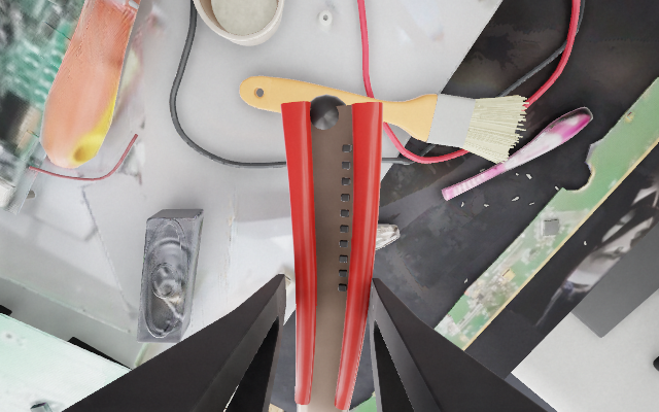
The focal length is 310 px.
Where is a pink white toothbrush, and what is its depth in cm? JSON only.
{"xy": [561, 134], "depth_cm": 21.5}
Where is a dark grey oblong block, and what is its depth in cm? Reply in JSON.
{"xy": [178, 263], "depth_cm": 18.8}
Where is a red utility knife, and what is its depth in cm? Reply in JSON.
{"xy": [336, 220], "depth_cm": 10.7}
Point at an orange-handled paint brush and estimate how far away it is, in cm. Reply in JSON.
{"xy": [459, 124], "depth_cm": 19.1}
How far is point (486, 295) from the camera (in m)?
0.248
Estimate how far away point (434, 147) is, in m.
0.230
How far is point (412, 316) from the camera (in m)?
0.077
